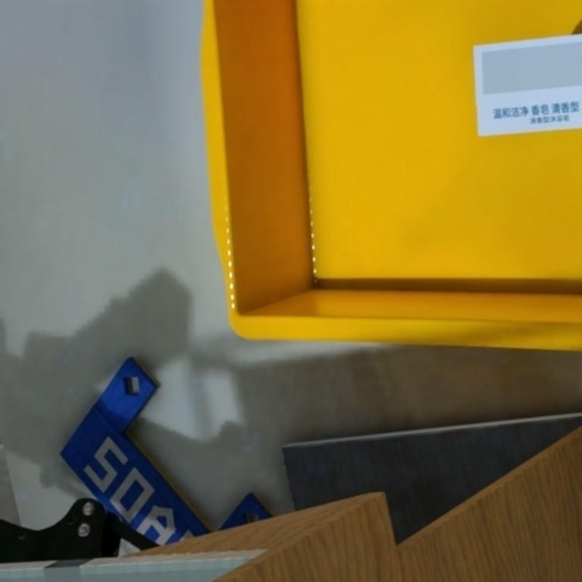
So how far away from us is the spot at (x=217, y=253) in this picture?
The spot at (x=217, y=253) lies at roughly 0.741 m from the camera.
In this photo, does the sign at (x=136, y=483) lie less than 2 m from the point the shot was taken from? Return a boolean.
True
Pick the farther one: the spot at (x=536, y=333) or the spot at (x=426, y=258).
From the camera's viewpoint, the farther of the spot at (x=536, y=333) and the spot at (x=426, y=258) is the spot at (x=426, y=258).
